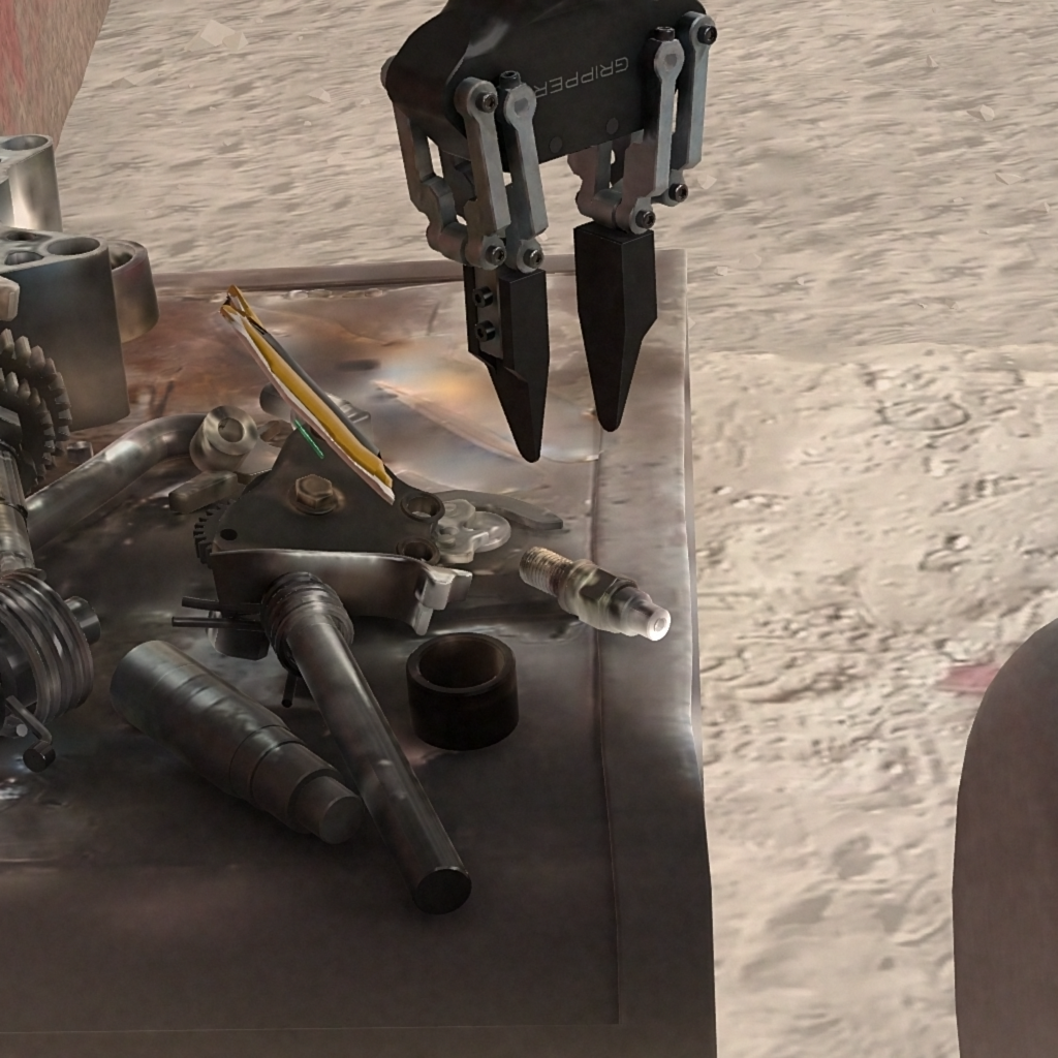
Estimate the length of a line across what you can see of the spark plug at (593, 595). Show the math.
Real span ≈ 1.6 cm
Edges: (582, 620), (606, 569)
Apparent span = √((606 - 582)² + (620 - 569)²) = 56 px
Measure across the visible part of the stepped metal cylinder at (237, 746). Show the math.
Real span ≈ 2.4 cm
Edges: (212, 783), (265, 707)
Apparent span = √((265 - 212)² + (783 - 707)²) = 93 px
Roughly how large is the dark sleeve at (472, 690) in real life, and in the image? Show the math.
Real span ≈ 3.0 cm
Edges: (408, 695), (517, 688)
Apparent span = √((517 - 408)² + (695 - 688)²) = 109 px
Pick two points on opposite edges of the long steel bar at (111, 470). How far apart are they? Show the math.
Real span ≈ 1.4 cm
Edges: (100, 451), (123, 489)
Apparent span = √((123 - 100)² + (489 - 451)²) = 44 px
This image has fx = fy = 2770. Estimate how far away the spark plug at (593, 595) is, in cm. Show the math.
Distance from the camera = focal length · real span / apparent span = 2770 · 1.6 / 56 = 79.1 cm
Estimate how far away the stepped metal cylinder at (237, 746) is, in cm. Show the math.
Distance from the camera = focal length · real span / apparent span = 2770 · 2.4 / 93 = 71.5 cm
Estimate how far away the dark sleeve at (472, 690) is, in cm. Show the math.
Distance from the camera = focal length · real span / apparent span = 2770 · 3.0 / 109 = 76.2 cm
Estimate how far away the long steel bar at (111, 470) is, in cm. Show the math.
Distance from the camera = focal length · real span / apparent span = 2770 · 1.4 / 44 = 88.1 cm
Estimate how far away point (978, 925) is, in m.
0.43
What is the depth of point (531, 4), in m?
0.71
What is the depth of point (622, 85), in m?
0.74
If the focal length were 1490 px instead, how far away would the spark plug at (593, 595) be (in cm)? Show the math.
Distance from the camera = focal length · real span / apparent span = 1490 · 1.6 / 56 = 42.6 cm
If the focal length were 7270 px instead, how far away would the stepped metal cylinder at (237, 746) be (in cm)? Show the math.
Distance from the camera = focal length · real span / apparent span = 7270 · 2.4 / 93 = 187.6 cm
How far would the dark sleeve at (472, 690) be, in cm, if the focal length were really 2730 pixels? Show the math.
Distance from the camera = focal length · real span / apparent span = 2730 · 3.0 / 109 = 75.1 cm
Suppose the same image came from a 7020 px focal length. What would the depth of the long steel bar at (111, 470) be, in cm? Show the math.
Distance from the camera = focal length · real span / apparent span = 7020 · 1.4 / 44 = 223.4 cm
